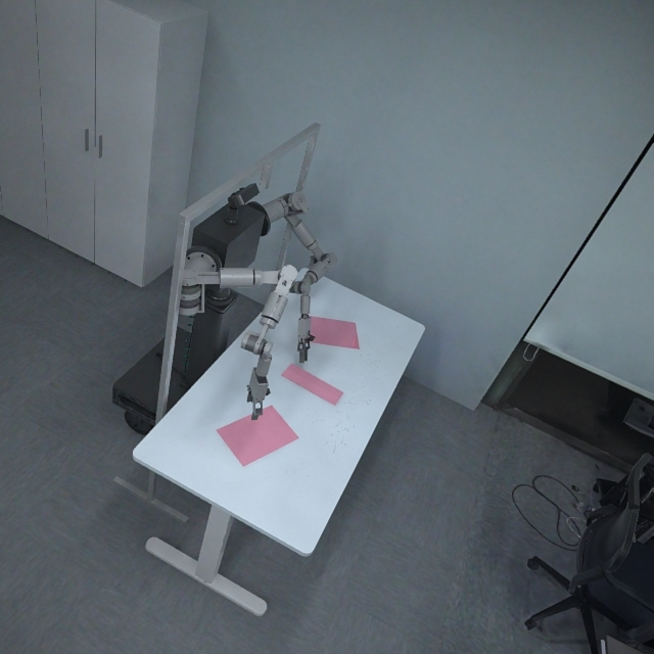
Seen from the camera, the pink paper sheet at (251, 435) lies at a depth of 2.54 m.
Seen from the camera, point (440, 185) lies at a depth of 3.39 m.
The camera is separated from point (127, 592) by 2.70 m.
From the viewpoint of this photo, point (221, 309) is 2.72 m away.
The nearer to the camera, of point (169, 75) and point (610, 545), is point (610, 545).
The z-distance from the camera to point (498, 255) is 3.48 m.
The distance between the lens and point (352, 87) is 3.29 m.
